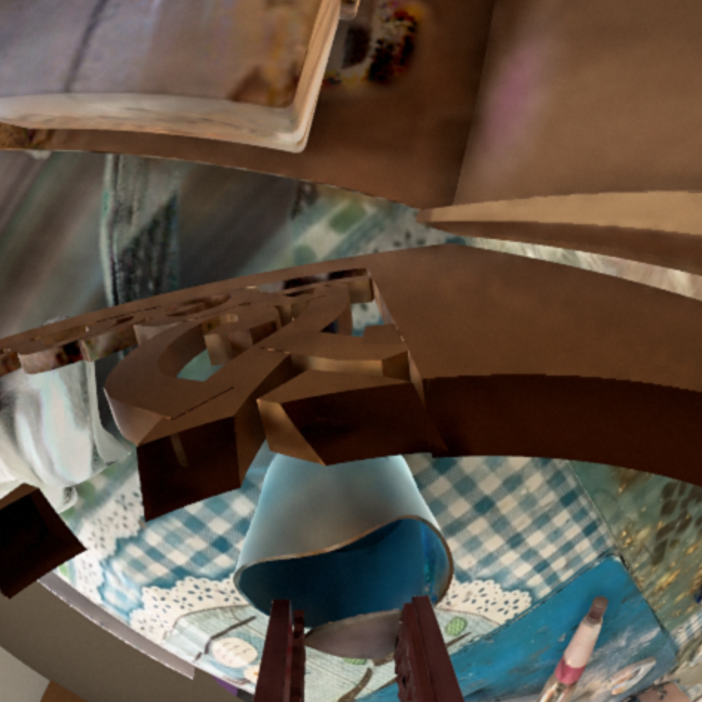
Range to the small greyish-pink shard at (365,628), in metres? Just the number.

0.081

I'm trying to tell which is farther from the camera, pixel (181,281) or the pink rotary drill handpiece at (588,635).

pink rotary drill handpiece at (588,635)

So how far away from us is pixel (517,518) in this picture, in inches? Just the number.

6.6

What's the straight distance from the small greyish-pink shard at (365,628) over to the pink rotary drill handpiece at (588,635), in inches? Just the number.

7.9

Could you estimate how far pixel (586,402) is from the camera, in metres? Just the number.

0.019

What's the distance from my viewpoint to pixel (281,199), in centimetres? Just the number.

12.4

